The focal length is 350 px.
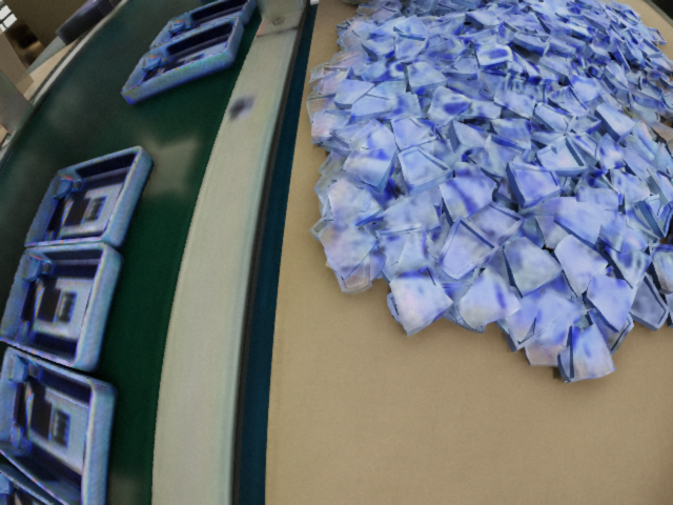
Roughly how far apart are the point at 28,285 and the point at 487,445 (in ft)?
0.99

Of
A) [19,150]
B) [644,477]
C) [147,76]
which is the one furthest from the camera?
[19,150]

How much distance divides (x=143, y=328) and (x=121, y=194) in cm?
8.4

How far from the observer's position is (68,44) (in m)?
0.53

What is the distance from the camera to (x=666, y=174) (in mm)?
118

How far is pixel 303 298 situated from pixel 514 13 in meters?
0.23

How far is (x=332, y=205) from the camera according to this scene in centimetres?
14.2

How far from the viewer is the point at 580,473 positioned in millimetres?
87

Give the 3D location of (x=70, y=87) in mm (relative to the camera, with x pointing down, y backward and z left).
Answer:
(-240, -365, 387)

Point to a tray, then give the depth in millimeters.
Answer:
(155,69), 287 millimeters

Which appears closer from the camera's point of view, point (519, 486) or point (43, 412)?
point (519, 486)

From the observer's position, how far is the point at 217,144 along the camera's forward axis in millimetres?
192

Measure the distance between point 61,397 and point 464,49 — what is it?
30.7cm

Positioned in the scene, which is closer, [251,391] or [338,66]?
[251,391]

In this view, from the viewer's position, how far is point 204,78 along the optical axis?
0.25 m

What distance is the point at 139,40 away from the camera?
362mm

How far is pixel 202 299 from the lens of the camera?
0.483 feet

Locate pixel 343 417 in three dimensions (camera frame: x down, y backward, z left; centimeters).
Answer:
(6.0, -11.7, -0.2)
